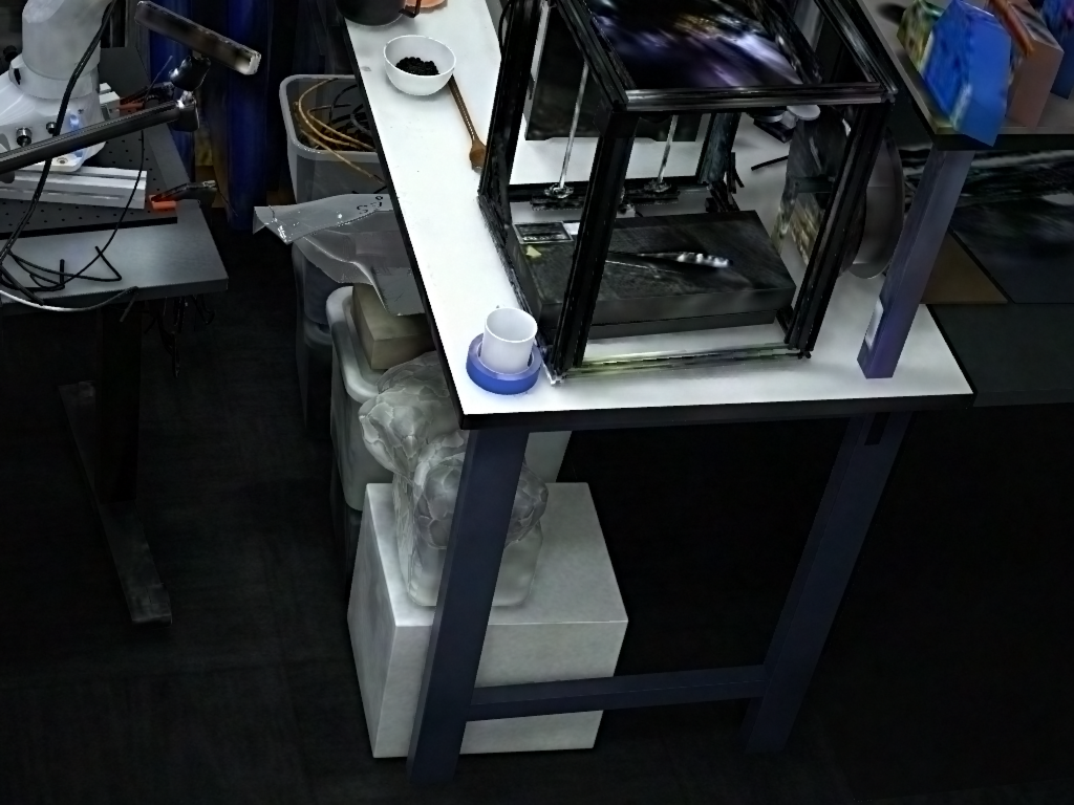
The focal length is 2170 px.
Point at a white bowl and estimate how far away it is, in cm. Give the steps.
Location: (411, 45)
Edge pixels: (385, 65), (454, 65)
Apparent size = 454 - 385 = 69 px
Real size ~ 11.5 cm
Depth = focal length * real size / apparent size = 2170 * 11.5 / 69 = 361.7 cm
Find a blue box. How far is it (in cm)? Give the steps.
Location: (961, 60)
Edge pixels: (951, 123), (988, 12)
Apparent size = sqrt((988 - 951)**2 + (123 - 12)**2) = 117 px
Real size ~ 14.5 cm
Depth = focal length * real size / apparent size = 2170 * 14.5 / 117 = 268.9 cm
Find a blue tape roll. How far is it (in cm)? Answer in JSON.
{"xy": [493, 385], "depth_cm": 295.4}
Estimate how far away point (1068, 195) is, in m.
3.54
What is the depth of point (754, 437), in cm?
430.9
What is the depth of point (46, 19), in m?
3.05
